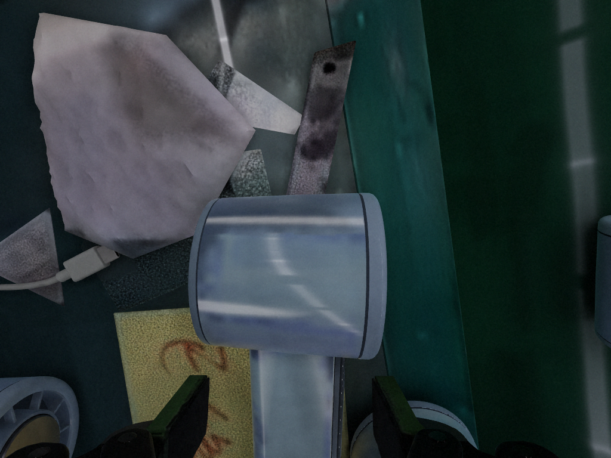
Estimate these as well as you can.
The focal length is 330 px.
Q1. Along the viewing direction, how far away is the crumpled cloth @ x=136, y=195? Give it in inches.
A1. The camera is 5.4 inches from the crumpled cloth @ x=136, y=195.

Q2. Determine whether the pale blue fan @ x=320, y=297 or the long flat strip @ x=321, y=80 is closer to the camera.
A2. Should be the pale blue fan.

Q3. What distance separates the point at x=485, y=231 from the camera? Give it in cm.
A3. 17.4 centimetres from the camera.

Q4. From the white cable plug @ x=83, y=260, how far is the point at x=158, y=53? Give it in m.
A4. ~0.096 metres

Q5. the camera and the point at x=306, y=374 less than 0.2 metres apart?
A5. Yes.

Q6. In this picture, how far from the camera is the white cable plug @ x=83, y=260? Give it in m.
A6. The white cable plug @ x=83, y=260 sits about 0.150 metres away.

